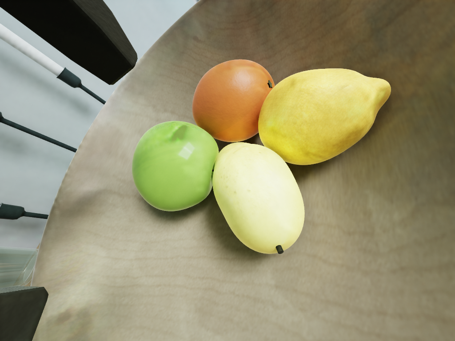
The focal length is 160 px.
To grasp the yellow fruit at x=328, y=128, what opening width is needed (cm)?
6.3 centimetres.
At what distance from the camera does the tall dark candle holder at x=50, y=140 appear (cm)?
33.8 centimetres.
how far away is the white candle at x=16, y=42 from the green apple at x=172, y=153
Answer in cm.
43.4 centimetres.
